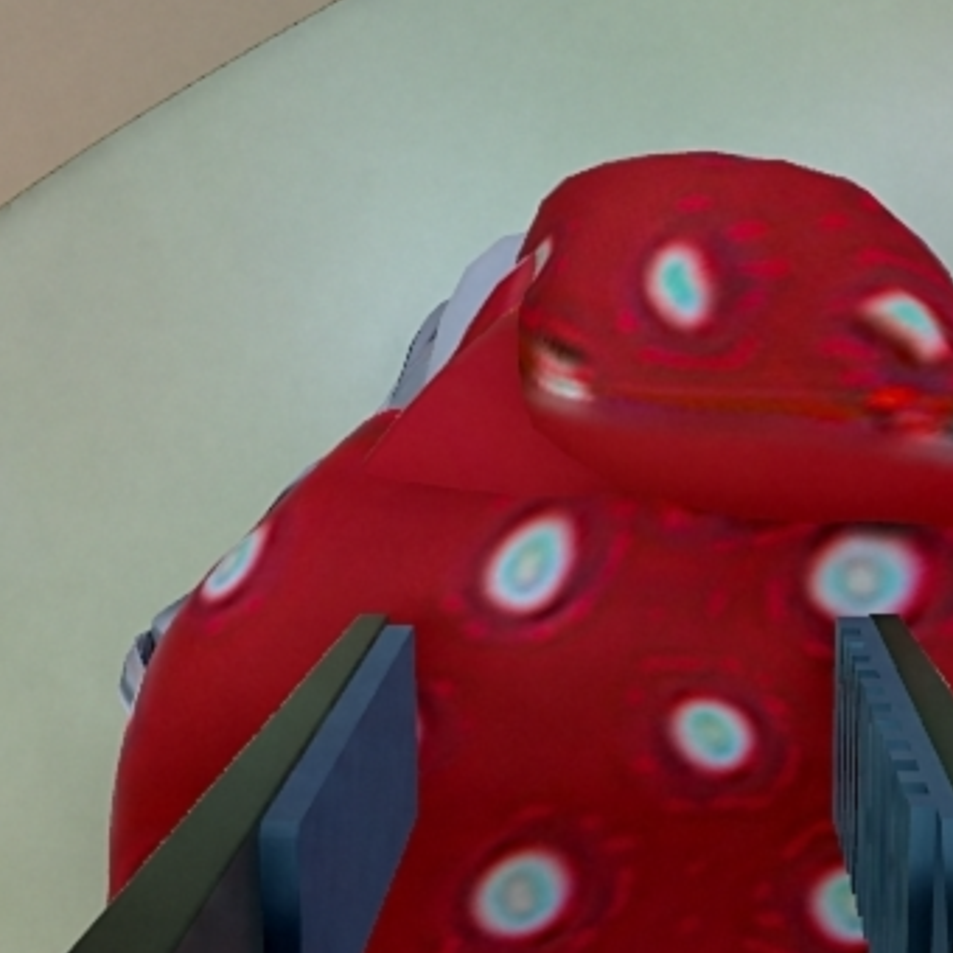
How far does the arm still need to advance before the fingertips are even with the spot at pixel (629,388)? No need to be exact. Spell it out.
Three centimetres
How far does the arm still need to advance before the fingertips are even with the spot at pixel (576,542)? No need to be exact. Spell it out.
Three centimetres
